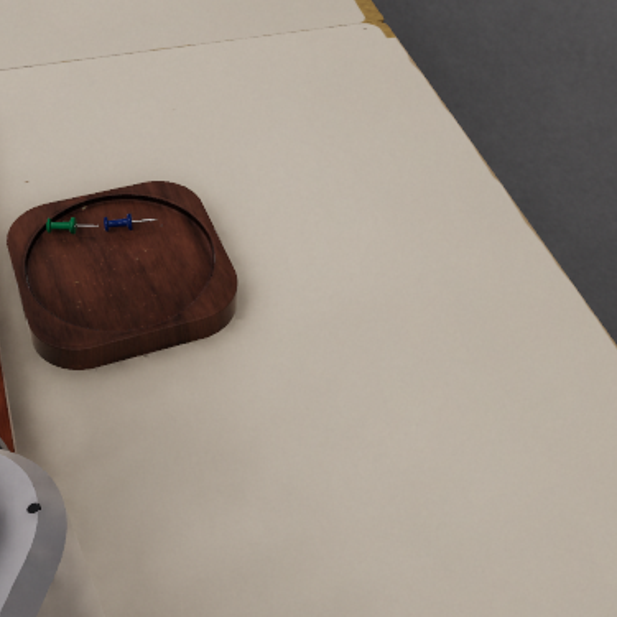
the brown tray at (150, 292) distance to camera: 0.415 m
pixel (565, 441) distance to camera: 0.395 m
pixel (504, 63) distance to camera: 0.949 m
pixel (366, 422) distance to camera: 0.393 m
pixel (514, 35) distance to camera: 0.923 m
